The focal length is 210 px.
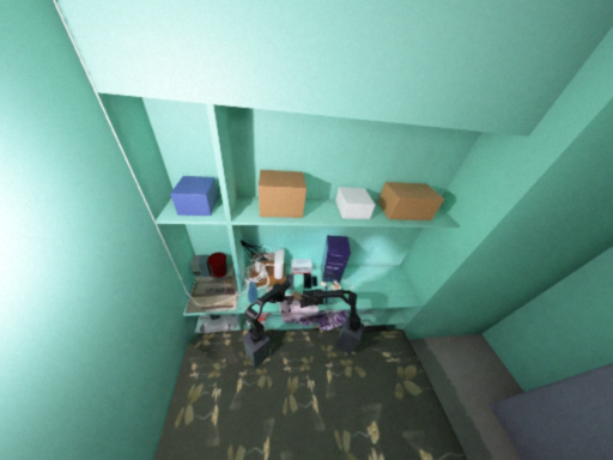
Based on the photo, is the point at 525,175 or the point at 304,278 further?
the point at 304,278

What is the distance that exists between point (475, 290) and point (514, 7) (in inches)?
71.75

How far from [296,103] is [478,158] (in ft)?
4.227

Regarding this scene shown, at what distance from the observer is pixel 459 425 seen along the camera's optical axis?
1.851m

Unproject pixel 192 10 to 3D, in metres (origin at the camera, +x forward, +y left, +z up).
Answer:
(0.680, 0.374, 0.719)

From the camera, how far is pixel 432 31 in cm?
78.5

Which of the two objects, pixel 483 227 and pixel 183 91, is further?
pixel 483 227

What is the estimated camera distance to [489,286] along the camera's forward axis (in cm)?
177.3

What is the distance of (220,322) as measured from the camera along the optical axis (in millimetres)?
1849

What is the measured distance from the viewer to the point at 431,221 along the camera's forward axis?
1.514 metres

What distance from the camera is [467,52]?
83.8 centimetres

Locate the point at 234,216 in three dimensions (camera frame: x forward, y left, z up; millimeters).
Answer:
(1299, 453, 86)

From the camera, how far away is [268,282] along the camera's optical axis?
1.779 meters

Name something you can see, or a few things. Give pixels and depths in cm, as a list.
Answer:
- dark red cylinder [213, 262]: 167.4 cm
- dark purple speaker box [340, 248]: 170.5 cm
- cardboard carton [291, 185]: 123.2 cm

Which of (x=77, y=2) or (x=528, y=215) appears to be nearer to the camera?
(x=77, y=2)

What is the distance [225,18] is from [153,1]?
216mm

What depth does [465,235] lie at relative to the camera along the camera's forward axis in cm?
147.1

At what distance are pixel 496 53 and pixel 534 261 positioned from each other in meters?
1.557
